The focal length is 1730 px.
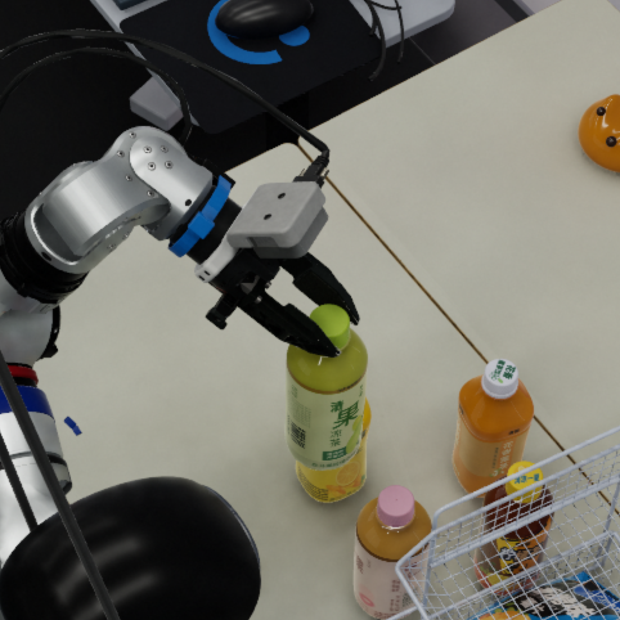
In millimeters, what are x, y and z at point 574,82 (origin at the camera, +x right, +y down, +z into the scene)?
(281, -241, 1848)

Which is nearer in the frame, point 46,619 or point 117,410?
point 46,619

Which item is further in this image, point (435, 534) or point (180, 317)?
point (180, 317)

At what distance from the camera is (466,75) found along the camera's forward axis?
1.854 meters

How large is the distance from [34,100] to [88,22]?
175mm

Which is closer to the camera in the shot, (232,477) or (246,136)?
(232,477)

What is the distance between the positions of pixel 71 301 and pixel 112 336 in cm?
5.9

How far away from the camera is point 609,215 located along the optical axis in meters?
1.740

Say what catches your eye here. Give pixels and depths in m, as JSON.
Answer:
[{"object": "green-capped drink bottle", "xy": [315, 389], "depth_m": 1.227}]

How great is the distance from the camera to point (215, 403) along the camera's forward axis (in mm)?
1604

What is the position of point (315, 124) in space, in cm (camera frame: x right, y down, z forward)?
(0.9, -26.9, 252.7)

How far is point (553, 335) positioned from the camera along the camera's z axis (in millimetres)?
1652

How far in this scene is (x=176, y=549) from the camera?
3.069 feet

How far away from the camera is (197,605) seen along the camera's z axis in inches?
36.78

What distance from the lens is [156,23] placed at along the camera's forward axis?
7.066ft

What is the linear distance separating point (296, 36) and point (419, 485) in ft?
2.548

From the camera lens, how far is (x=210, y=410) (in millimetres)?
1599

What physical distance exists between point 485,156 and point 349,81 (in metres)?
0.820
